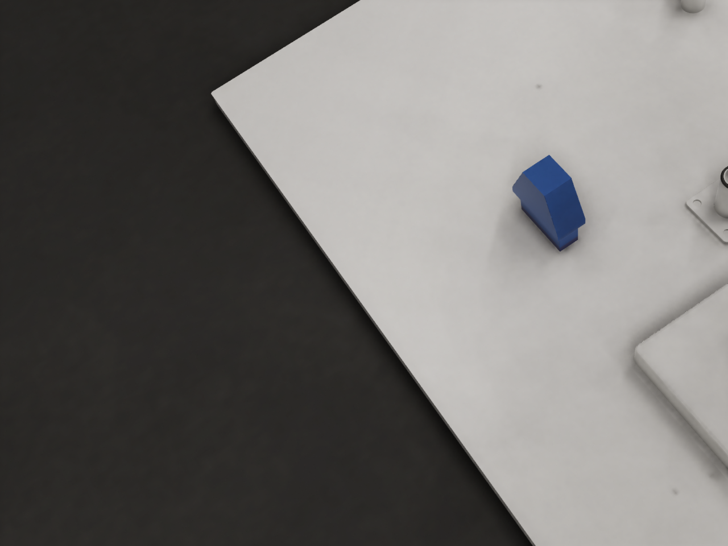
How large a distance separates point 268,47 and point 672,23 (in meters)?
0.14

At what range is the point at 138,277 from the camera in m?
0.32

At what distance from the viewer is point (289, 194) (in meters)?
0.31

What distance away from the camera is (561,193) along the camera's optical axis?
263 millimetres

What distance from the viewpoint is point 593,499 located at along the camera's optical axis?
0.25 metres

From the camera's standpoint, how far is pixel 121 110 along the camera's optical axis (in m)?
0.35

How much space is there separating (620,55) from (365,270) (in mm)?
107

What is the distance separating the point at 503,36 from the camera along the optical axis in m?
0.32

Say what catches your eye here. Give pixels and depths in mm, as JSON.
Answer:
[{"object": "small blue block", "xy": [545, 184], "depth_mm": 263}]

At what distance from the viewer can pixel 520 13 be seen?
1.067 ft

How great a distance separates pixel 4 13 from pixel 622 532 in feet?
0.98

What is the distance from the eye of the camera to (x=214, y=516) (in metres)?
0.27

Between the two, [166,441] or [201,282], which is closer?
[166,441]

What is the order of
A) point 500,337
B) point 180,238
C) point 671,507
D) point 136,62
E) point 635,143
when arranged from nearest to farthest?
point 671,507, point 500,337, point 635,143, point 180,238, point 136,62

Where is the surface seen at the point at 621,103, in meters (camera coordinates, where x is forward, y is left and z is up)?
(0.301, -0.079, 0.052)

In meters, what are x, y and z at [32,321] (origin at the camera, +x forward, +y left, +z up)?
(0.315, 0.107, -0.016)

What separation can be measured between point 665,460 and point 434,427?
0.06 meters

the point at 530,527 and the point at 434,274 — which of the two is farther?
the point at 434,274
